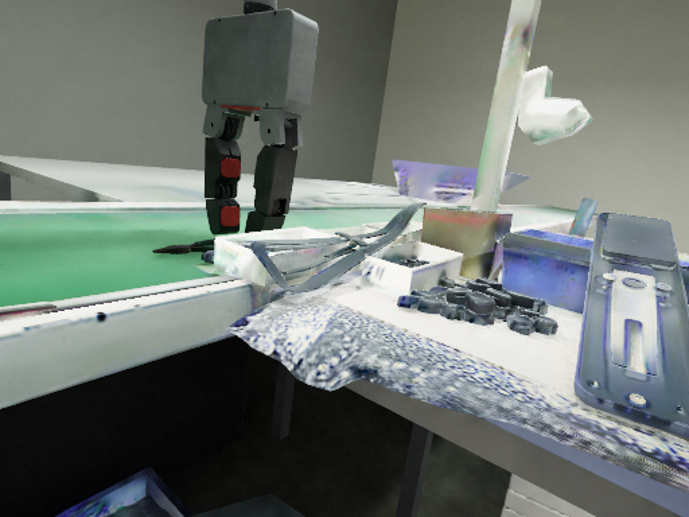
Q: What's farther from the viewpoint: the long dark curved strips at (333, 272) or the pliers at (206, 244)?
A: the pliers
Q: Distance between the dark back plate at (630, 329) and the pliers at (206, 244) please
A: about 49.5 cm
Q: What is the distance between the camera and the dark back plate at (630, 329)?
A: about 34.5 cm
Q: Please compute the straight-line distance between point (314, 251) and the long dark curved strips at (333, 272).
A: about 5.3 cm
